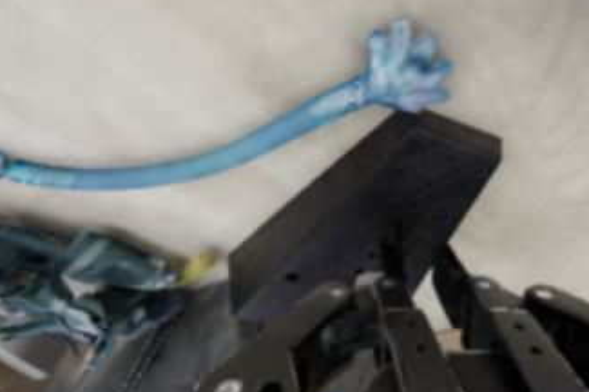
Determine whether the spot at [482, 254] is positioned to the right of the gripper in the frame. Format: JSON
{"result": true}
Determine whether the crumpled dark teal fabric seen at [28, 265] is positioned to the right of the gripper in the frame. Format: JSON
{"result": false}
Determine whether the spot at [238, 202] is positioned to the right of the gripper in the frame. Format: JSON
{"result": false}
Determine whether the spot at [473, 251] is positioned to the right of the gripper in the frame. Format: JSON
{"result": true}
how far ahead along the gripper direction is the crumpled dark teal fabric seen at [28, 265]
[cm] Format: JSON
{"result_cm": 3.6}
